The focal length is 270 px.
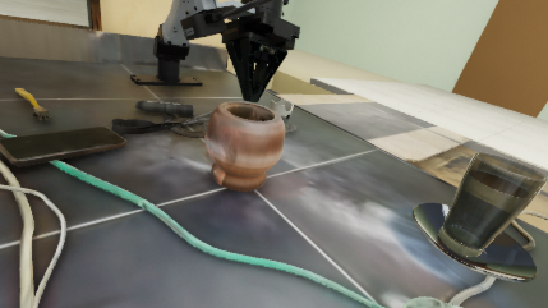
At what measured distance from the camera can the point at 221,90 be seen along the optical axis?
868mm

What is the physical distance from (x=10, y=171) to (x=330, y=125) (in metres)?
0.67

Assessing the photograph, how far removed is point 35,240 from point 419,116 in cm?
181.8

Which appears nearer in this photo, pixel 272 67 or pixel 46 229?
pixel 46 229

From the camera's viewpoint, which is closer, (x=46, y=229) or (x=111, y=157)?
(x=46, y=229)

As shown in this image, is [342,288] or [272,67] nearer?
[342,288]

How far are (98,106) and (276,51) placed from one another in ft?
1.37

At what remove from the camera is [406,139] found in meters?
1.16

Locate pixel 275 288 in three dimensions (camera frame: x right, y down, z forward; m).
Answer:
(0.001, 0.133, 0.262)

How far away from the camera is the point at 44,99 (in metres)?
0.53

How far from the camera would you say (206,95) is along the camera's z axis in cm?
78.3

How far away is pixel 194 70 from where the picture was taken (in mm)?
1032

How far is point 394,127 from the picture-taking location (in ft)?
4.29

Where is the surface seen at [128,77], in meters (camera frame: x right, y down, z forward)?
(-0.428, -0.225, 0.778)

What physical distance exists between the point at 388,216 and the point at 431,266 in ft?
0.31

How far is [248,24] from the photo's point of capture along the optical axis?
343 mm

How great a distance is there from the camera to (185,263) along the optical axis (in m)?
0.26
